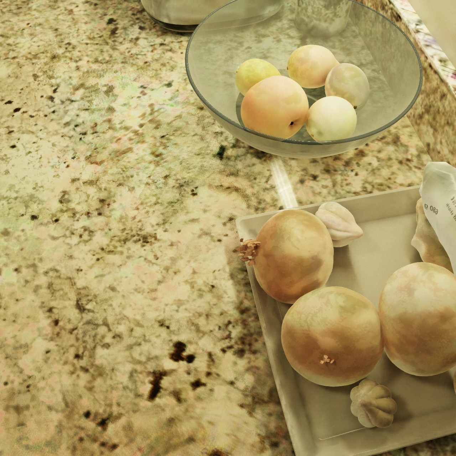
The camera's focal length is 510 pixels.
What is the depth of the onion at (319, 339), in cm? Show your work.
True size: about 9.1 cm
Edge pixels: (283, 349), (381, 324)
Size in pixels = sqrt((381 - 283)^2 + (349 - 324)^2) = 101 px
Distance from the camera = focal length * true size / size in pixels = 510 * 9.1 / 101 = 46.0 cm
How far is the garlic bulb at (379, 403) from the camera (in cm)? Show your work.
True size: about 3.8 cm
Edge pixels: (351, 403), (396, 403)
Size in pixels = 396 - 351 = 45 px
Distance from the camera = focal length * true size / size in pixels = 510 * 3.8 / 45 = 43.1 cm
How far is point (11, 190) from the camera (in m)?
0.646
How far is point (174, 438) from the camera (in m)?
0.483
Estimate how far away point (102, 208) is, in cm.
63.0
